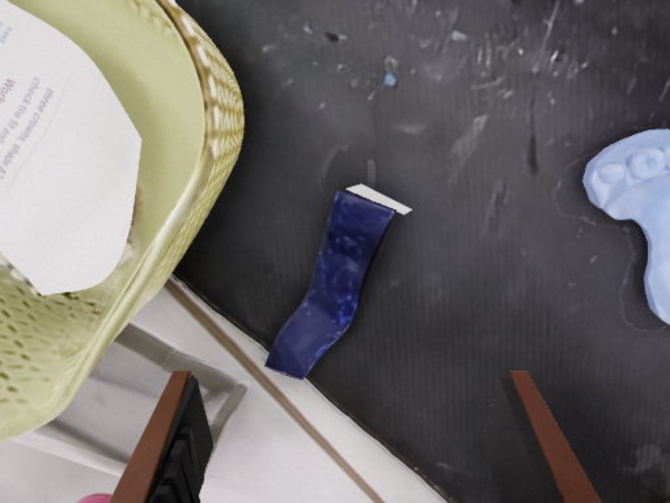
- Is the blue articulating paper strip within 28 millimeters of the gripper's line of approach? Reply YES or NO.
- YES.
- Okay so which is closer to the fingers, the surface at column 207, row 91 or the surface at column 390, row 85?
- The surface at column 207, row 91.
- Q: lateral offset of the surface at column 420, row 269 from the end effector's fingertips.
- Right 30 millimeters.
- By how much should the gripper move forward to bring its tips level with the blue articulating paper strip?
- 63 millimeters.
